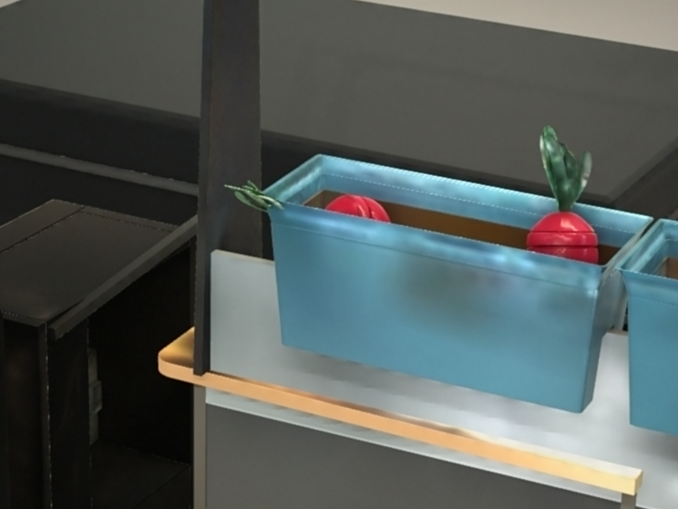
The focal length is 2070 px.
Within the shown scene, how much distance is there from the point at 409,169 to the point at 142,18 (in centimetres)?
71.8

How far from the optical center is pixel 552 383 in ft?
4.688

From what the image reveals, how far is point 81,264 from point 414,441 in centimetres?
79.9

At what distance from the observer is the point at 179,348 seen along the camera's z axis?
5.339ft

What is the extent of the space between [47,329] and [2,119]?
72.8cm

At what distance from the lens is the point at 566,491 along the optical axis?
1.491 meters

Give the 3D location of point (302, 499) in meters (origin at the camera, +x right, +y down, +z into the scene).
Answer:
(-0.028, 0.189, 1.596)

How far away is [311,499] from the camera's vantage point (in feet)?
5.225

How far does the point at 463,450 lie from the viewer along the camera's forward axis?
4.926 ft

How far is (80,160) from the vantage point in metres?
2.729

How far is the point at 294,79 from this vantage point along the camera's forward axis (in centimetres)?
279.7

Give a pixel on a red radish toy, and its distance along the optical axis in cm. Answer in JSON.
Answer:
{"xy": [580, 240], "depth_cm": 142.0}

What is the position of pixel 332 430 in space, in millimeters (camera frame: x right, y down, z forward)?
(-5, 132, 1561)

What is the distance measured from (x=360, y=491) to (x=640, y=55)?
1.511 m

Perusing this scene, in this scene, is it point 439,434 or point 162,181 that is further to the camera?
point 162,181

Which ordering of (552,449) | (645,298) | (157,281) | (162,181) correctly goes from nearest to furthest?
(645,298) → (552,449) → (157,281) → (162,181)

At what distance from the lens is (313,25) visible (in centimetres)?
304.8

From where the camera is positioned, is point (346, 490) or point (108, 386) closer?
point (346, 490)
